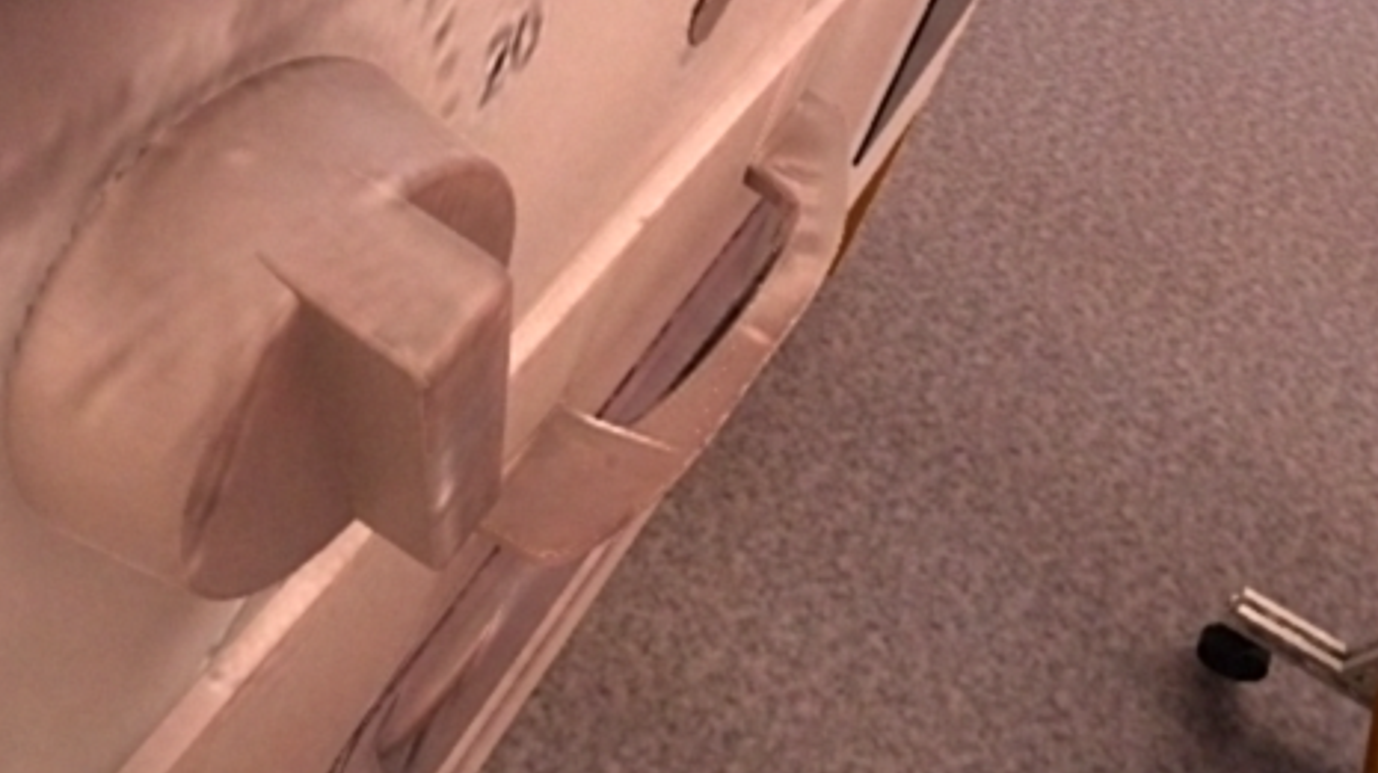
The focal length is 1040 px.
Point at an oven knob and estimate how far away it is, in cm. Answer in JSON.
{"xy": [336, 362], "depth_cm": 6.7}
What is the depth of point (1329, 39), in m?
1.125
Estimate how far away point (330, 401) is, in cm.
7.3
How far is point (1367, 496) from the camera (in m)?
0.799
